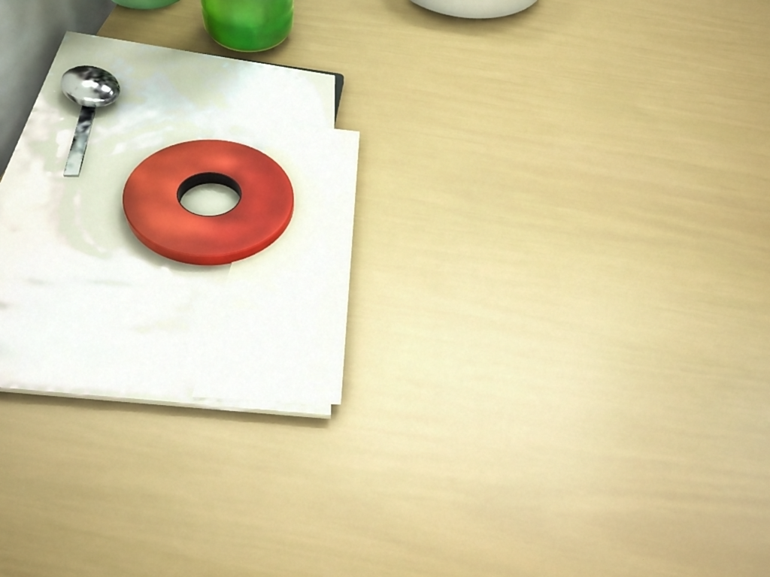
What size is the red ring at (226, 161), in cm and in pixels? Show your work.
Real span ≈ 9.8 cm
Edges: (122, 202), (294, 202)
Span in the image = 294 - 122 = 172 px
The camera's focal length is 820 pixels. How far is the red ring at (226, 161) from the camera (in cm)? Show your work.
Distance from the camera = focal length · real span / span in the image = 820 · 9.8 / 172 = 46.7 cm
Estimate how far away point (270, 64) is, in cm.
58.4
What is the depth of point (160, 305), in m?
0.439
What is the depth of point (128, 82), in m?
0.555
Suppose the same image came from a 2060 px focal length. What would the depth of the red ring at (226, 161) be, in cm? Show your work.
Distance from the camera = focal length · real span / span in the image = 2060 · 9.8 / 172 = 117.4 cm
